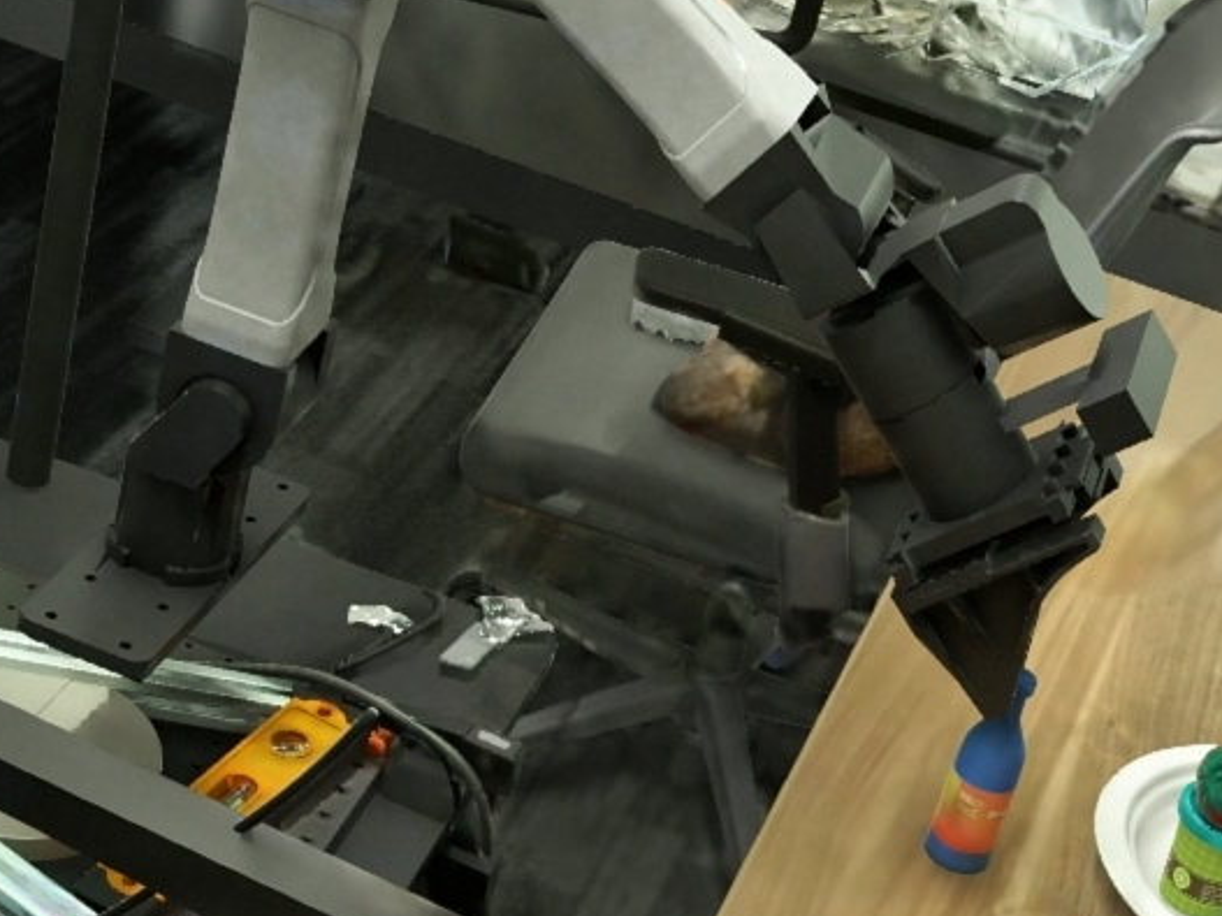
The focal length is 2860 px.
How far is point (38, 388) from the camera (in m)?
1.741
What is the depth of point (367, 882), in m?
0.949
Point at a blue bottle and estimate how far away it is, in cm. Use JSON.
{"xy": [970, 791], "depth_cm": 136.6}
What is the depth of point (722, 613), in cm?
309.0
